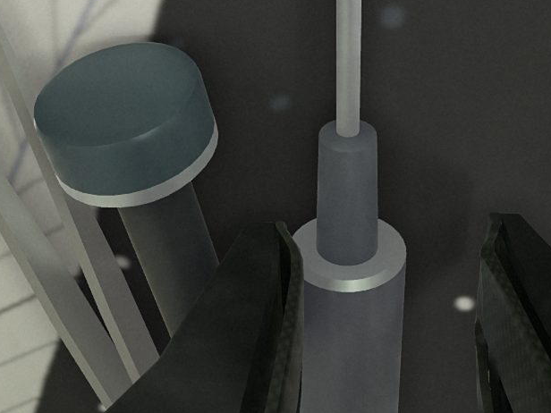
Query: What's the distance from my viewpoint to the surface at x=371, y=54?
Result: Maybe 11.4 centimetres.
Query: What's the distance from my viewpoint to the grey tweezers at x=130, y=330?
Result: Maybe 13.6 centimetres.
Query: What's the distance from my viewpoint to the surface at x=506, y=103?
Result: Maybe 11.7 centimetres.
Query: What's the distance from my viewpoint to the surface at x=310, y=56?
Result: Maybe 11.5 centimetres.
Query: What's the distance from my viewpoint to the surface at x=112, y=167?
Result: Maybe 10.3 centimetres.
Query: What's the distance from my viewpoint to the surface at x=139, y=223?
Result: Maybe 11.4 centimetres.
